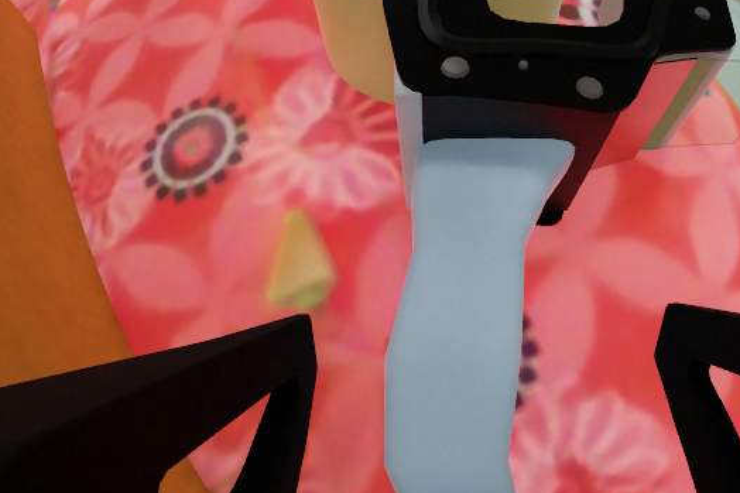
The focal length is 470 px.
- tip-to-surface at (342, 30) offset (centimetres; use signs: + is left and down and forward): 4.6, -7.2, 10.0
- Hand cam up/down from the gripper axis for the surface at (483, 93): up
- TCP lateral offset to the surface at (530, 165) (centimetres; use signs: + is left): -1.5
